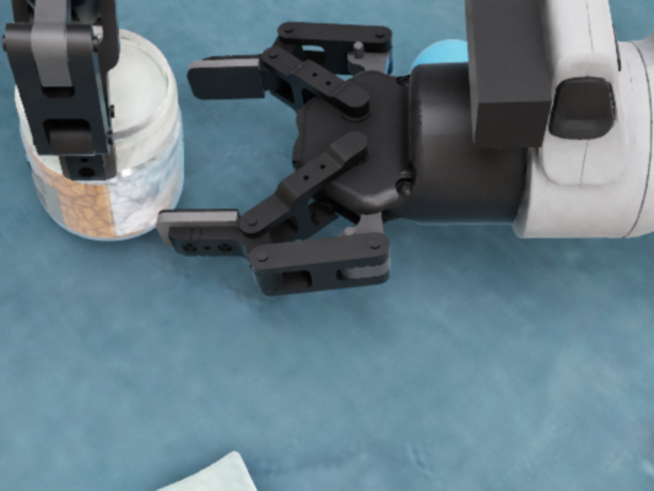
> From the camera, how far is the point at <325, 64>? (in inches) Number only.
15.6
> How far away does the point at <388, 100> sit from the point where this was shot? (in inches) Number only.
14.1
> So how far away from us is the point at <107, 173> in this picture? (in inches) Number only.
12.5
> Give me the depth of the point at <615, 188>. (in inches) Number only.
12.2
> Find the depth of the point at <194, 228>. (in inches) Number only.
13.1
